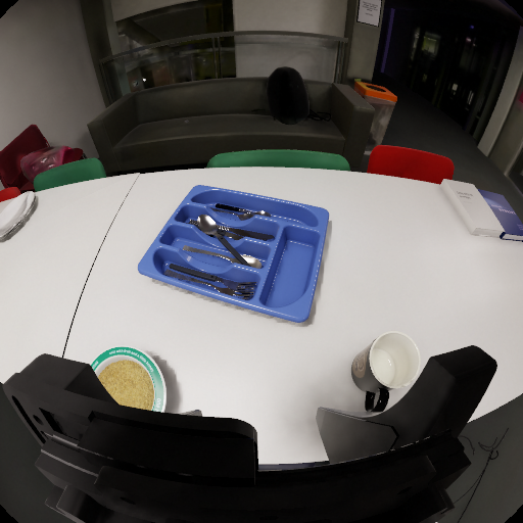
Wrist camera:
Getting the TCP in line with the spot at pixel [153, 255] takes 21.0 cm left and 2.4 cm up.
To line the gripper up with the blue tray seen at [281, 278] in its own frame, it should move 5.1 cm right and 2.5 cm down.
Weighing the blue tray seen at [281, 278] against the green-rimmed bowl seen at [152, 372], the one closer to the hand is the green-rimmed bowl.
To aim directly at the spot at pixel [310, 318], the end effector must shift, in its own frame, down.
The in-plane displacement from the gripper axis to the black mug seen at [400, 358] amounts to 24.6 cm right and 11.9 cm down.
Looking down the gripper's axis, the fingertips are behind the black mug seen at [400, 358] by 18.8 cm.
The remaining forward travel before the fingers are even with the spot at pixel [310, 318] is 29.5 cm.
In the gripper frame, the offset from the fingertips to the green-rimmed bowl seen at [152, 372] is 16.6 cm left, 12.5 cm down and 18.2 cm forward.
